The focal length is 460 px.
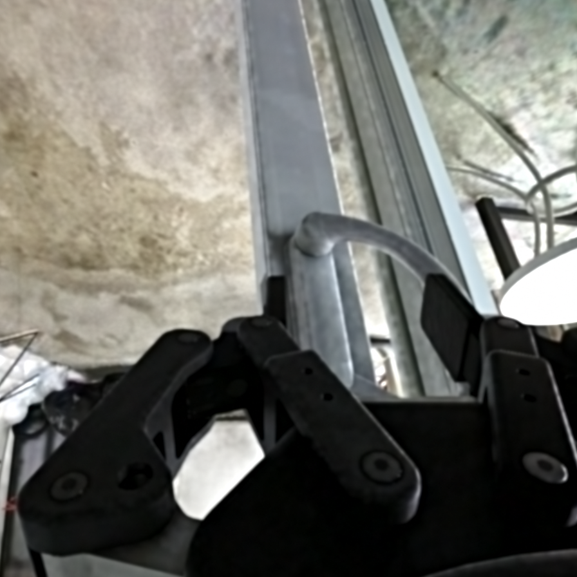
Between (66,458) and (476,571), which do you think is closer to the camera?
(476,571)

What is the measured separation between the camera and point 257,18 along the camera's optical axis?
15.44 inches

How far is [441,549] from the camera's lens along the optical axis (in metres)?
0.067

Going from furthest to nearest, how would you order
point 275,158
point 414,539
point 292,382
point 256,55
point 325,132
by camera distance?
point 256,55 → point 325,132 → point 275,158 → point 292,382 → point 414,539

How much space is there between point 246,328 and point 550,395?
68mm

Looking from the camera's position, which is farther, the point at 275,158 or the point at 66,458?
the point at 275,158

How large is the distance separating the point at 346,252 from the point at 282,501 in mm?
229

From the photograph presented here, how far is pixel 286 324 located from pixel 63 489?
0.071 metres

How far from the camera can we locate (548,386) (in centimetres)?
9.1

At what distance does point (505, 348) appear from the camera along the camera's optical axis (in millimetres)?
112

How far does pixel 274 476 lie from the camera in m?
0.078

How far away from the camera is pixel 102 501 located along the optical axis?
0.070 m

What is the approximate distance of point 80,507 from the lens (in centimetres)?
6.9

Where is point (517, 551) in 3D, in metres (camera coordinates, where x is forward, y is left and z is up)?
(0.067, -0.032, -0.037)

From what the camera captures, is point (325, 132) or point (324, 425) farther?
point (325, 132)

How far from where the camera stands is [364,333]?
0.874ft

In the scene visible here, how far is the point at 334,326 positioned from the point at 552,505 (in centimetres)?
17.9

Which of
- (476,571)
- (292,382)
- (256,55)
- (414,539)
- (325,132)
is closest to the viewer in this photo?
(476,571)

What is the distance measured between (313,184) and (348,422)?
25.1 cm

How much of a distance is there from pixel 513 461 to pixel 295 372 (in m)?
0.041

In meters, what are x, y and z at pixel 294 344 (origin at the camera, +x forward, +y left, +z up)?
(0.111, -0.001, -0.014)

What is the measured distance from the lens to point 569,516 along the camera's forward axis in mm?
68

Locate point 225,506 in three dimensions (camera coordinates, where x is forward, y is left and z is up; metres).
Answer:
(0.073, 0.010, -0.034)
